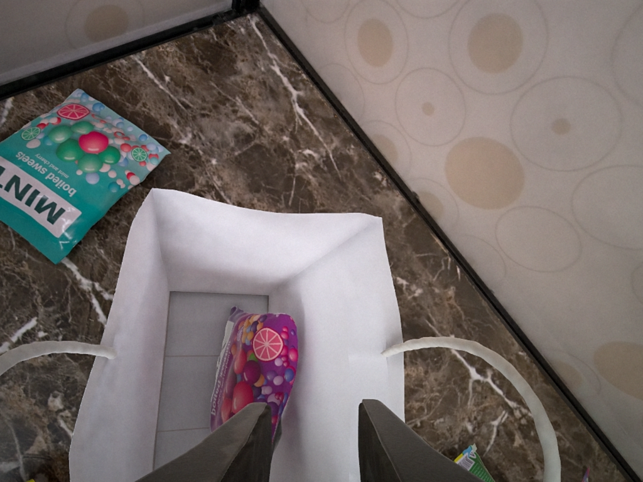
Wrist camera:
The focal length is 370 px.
In end-effector coordinates, the vertical delta from the gripper's pointing axis to the spot at pixel (437, 440) is 26.7 centimetres down.
Along the tool axis, the spot at pixel (168, 140) sits beyond the tool tip by 38.5 centimetres.
Only counting the approach direction, the spot at pixel (437, 440) is forward of the fingertip plane by 32.9 centimetres.
To reach the spot at pixel (437, 440), the hand has to go right.
Pointing the TCP at the spot at pixel (168, 140) means moving it in the image up.
The straight-line distance between the gripper tips and the spot at pixel (327, 353) is 17.0 centimetres.
